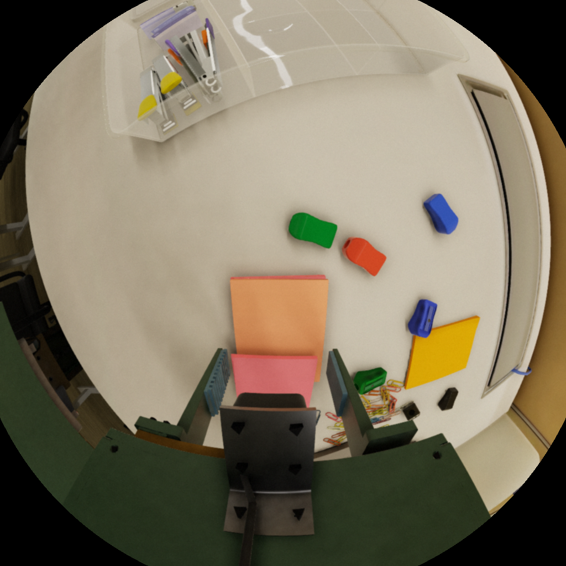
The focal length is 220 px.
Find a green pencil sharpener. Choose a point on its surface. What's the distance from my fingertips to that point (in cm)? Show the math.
Where the fingertips would meet: at (277, 363), depth ≈ 15.6 cm
Green pencil sharpener: at (297, 225), depth ≈ 14.6 cm
Forward = object depth - fingertip depth = 14.6 - 15.6 = -1.0 cm
Right of the fingertips ≈ 1.4 cm
Down from the fingertips ≈ -10.1 cm
Straight-line distance = sqrt(forward^2 + right^2 + down^2) = sqrt((-1.0)^2 + 1.4^2 + (-10.1)^2) = 10.2 cm
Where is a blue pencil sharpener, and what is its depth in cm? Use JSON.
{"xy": [423, 323], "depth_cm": 16.9}
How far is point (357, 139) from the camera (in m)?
0.142
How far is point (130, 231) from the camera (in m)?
0.163
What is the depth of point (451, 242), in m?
0.163
